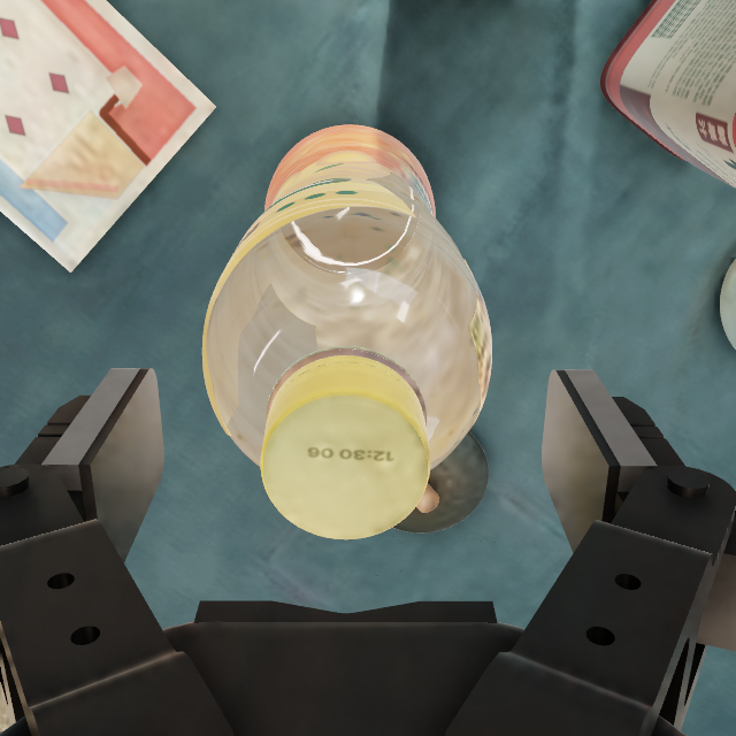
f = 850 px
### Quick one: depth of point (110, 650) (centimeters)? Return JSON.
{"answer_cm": 7.2}

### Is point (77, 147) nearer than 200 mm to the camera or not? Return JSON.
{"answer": false}

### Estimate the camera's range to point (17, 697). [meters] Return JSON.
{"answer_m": 0.088}

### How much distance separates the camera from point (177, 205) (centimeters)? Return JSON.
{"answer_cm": 34.7}

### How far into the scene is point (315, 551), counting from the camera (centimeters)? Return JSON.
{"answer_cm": 41.4}

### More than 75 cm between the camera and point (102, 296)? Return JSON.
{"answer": false}

